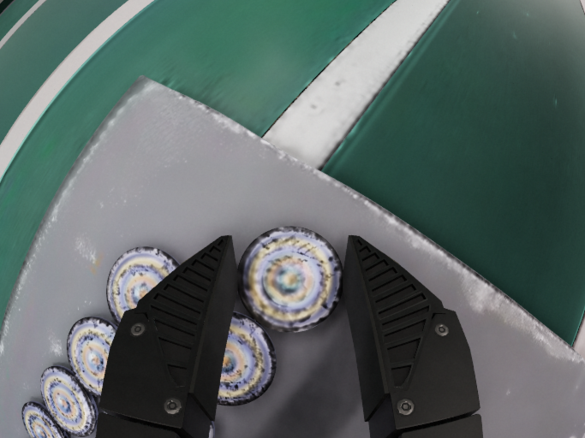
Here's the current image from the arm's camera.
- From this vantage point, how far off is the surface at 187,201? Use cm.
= 13.5
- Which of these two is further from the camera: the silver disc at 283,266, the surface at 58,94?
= surface at 58,94
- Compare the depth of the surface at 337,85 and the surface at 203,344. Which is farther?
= surface at 337,85
